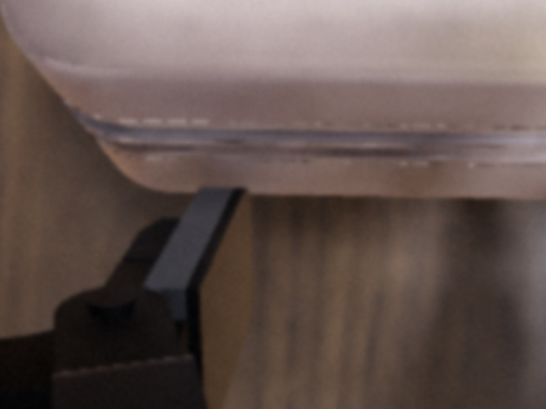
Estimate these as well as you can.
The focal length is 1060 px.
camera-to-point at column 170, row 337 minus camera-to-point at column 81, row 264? -0.098 m.
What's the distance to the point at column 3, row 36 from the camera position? 0.213 m.
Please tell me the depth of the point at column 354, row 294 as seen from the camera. 0.201 m.
